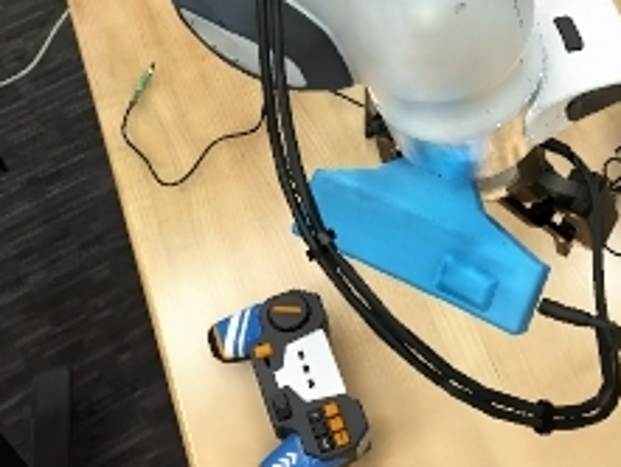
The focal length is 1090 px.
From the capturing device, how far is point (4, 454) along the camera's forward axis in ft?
4.784

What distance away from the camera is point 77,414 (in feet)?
6.256

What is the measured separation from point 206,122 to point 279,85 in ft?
1.865

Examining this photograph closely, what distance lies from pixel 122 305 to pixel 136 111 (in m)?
1.079

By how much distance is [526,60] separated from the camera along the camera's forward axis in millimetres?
500

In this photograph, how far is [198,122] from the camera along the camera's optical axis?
984 millimetres

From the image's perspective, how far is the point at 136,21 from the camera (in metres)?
1.066

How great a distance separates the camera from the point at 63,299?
2.056 m

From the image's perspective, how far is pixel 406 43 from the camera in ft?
1.435

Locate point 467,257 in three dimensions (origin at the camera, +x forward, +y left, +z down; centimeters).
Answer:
(54.1, -7.8, 1.2)

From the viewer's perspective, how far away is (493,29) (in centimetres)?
44.4

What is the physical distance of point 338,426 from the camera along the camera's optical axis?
75.6cm

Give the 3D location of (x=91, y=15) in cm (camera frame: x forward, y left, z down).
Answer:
(107.8, 21.5, -21.4)

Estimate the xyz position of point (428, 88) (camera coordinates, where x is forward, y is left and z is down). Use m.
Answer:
(0.467, -0.051, -0.062)

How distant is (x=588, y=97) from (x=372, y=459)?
355 millimetres
